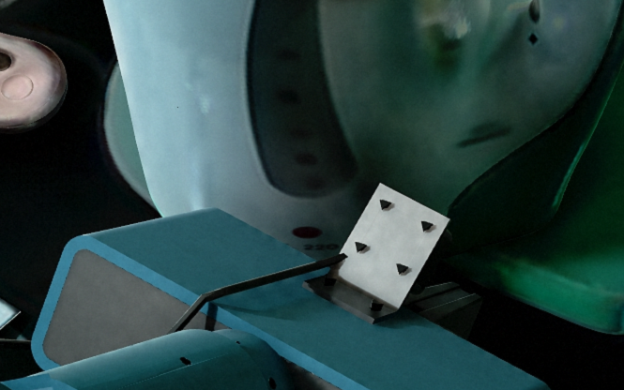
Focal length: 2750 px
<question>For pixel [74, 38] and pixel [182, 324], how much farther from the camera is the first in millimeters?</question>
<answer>260 millimeters</answer>
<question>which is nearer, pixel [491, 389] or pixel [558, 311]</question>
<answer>pixel [491, 389]</answer>
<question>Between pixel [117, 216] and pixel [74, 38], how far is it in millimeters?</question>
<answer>89 millimeters</answer>
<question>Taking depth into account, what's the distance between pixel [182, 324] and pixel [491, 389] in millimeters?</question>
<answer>99 millimeters</answer>
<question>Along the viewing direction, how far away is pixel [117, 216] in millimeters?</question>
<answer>1034 millimeters</answer>
